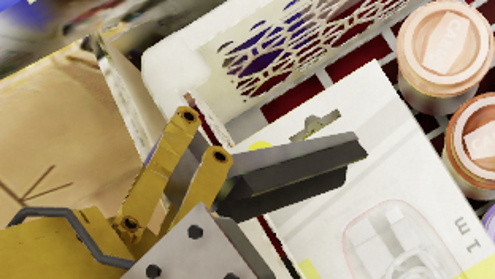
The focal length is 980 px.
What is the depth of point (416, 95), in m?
0.55
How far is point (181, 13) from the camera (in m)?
0.51
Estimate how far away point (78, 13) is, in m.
0.47
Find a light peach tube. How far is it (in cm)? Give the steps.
Position in the image: (446, 65)
Endpoints: (398, 35), (482, 77)
Size in the image = √((482 - 398)² + (77 - 35)²) = 94 px
True size ≈ 5.0 cm
Distance from the camera = focal length × true size / size in the image = 980 × 5.0 / 94 = 52.1 cm
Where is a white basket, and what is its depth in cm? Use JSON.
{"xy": [192, 75], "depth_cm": 46.1}
